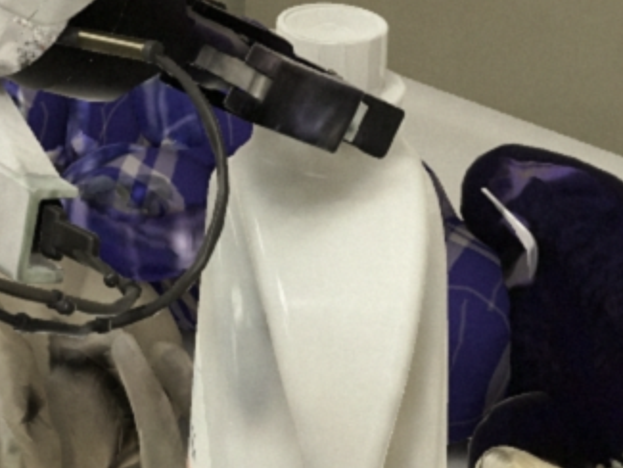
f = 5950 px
Of the white laundry detergent bottle @ <319, 430> and the point at <138, 181>, which lies nearer to the camera?
=> The white laundry detergent bottle @ <319, 430>.
How far back from the lens is the point at <346, 114>?
=> 227 cm.
is the camera less than 600 cm away from the point at <23, 104>
=> Yep.
How distant is the point at <363, 163> from the white laundry detergent bottle @ <319, 430>?
=> 11 cm.
the camera and the point at <229, 444> less than 600 cm apart?
=> Yep.
How far into the scene is the point at <363, 163>, counting from the camera?
=> 233 cm.
